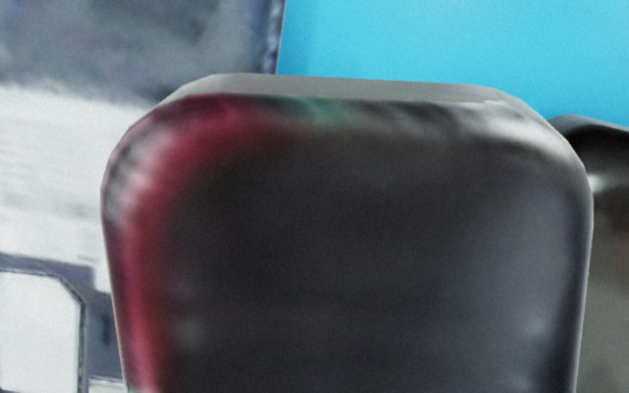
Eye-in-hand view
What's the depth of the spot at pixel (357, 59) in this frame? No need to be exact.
Its depth is about 13 cm.
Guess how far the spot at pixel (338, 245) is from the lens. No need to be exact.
The spot at pixel (338, 245) sits about 7 cm away.
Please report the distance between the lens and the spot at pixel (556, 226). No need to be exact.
6 cm, roughly.
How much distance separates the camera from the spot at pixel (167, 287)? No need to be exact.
It's 7 cm away.
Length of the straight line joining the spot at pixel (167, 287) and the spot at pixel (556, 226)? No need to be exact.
About 4 cm.
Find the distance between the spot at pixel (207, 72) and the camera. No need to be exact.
Approximately 11 cm.
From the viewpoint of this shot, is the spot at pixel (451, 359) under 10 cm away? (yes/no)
yes
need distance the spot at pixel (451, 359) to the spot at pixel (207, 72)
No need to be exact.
approx 7 cm
